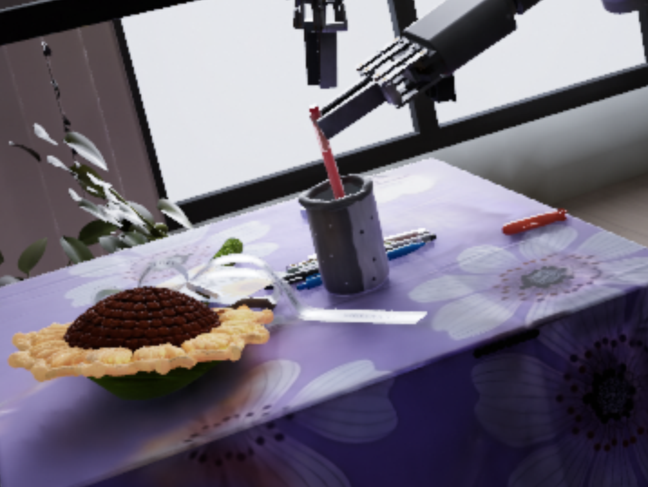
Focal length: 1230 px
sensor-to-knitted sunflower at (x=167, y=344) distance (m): 1.01
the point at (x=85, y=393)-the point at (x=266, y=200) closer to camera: point at (x=85, y=393)
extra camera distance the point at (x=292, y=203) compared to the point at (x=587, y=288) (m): 0.49
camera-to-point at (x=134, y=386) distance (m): 1.03
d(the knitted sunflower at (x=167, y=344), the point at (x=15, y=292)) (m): 0.51
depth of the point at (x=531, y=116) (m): 2.85
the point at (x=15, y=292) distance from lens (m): 1.46
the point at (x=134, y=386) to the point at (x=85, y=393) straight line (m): 0.10
